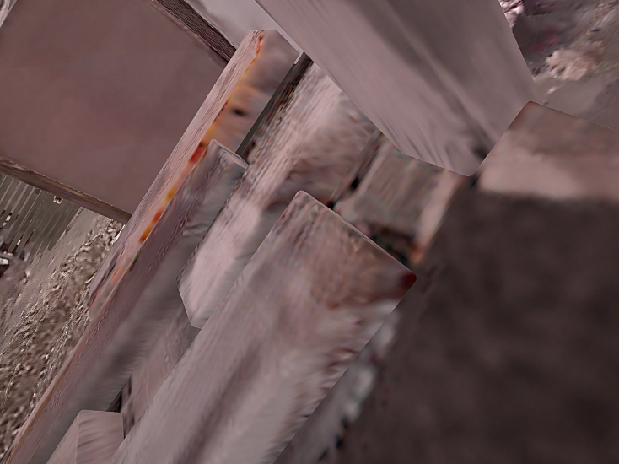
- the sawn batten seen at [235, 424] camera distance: 11 cm
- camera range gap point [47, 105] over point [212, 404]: 40 cm
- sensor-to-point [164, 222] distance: 23 cm
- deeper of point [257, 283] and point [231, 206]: Point [231, 206]
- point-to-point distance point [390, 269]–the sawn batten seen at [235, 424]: 7 cm
